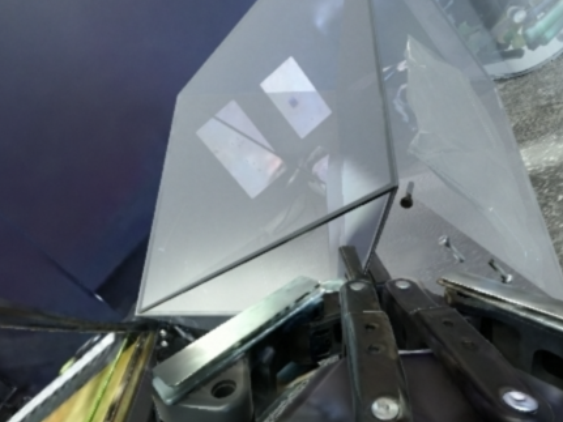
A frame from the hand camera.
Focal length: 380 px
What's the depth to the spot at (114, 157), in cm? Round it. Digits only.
66

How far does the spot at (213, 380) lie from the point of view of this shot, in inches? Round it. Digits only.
3

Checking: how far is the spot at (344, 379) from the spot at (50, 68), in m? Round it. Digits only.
0.71

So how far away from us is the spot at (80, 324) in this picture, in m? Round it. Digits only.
0.38

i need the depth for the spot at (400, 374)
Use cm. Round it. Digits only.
8

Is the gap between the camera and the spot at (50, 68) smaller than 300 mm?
no

